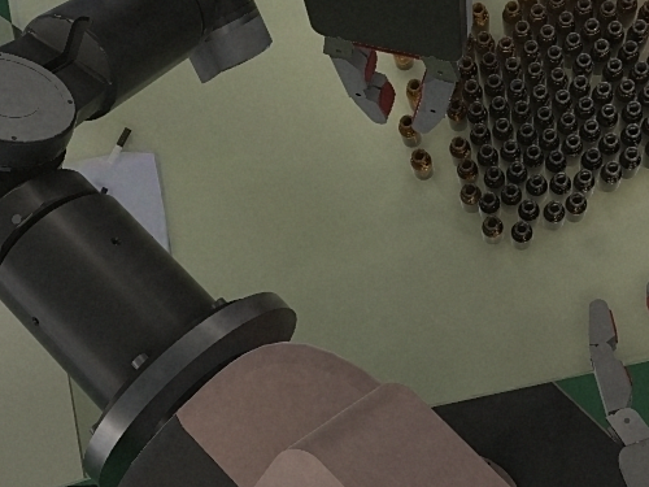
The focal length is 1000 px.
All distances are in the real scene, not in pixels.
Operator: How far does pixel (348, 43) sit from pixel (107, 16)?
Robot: 27 cm
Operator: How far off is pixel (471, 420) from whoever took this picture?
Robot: 154 cm
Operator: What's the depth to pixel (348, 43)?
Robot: 94 cm
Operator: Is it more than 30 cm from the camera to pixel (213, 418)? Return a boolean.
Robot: true
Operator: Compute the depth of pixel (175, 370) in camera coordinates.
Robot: 58 cm
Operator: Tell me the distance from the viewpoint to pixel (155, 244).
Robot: 68 cm
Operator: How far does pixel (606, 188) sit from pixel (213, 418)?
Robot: 66 cm
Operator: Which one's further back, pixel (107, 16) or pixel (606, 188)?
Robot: pixel (606, 188)
